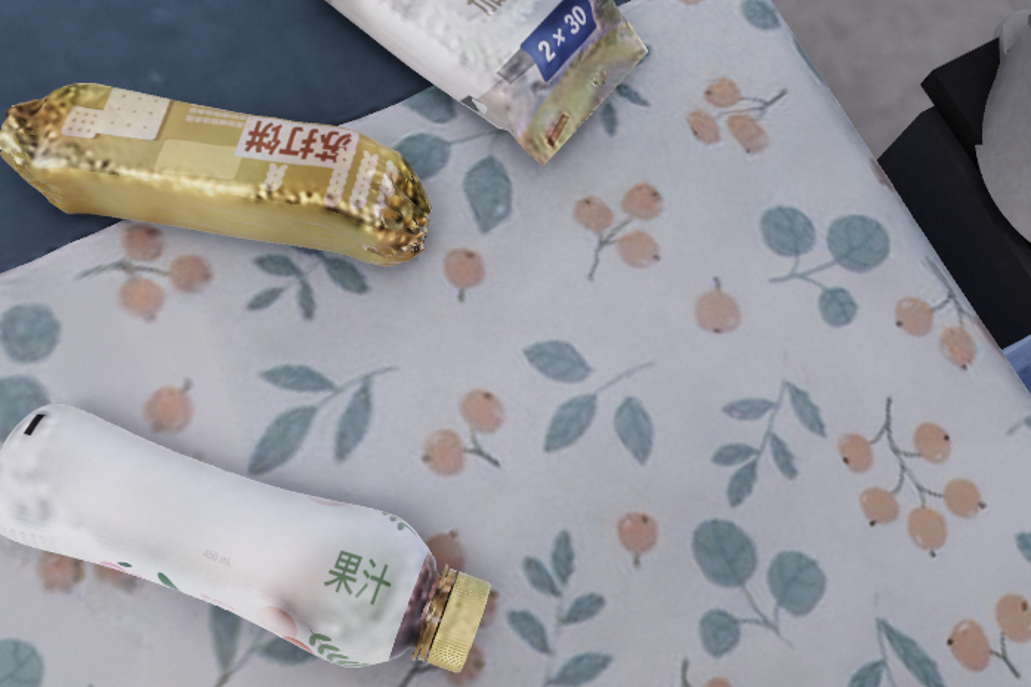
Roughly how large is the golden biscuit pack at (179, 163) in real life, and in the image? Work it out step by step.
True size: about 20.4 cm
Edge pixels: (0, 134), (431, 206)
Size in the image = sqrt((431 - 0)^2 + (206 - 134)^2) = 437 px
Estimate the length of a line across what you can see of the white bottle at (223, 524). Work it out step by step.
True size: about 5.7 cm
Edge pixels: (198, 598), (240, 475)
Size in the image = sqrt((240 - 198)^2 + (598 - 475)^2) = 130 px
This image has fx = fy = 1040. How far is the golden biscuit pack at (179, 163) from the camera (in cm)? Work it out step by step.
Depth = focal length * true size / size in the image = 1040 * 20.4 / 437 = 48.5 cm
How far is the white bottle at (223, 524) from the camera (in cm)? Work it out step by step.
Depth = focal length * true size / size in the image = 1040 * 5.7 / 130 = 45.6 cm
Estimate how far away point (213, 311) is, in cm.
53.2
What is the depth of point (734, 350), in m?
0.55
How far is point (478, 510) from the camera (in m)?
0.52
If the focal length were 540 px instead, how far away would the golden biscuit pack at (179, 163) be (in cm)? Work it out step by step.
Depth = focal length * true size / size in the image = 540 * 20.4 / 437 = 25.2 cm
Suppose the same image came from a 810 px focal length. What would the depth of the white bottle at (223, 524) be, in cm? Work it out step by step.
Depth = focal length * true size / size in the image = 810 * 5.7 / 130 = 35.5 cm
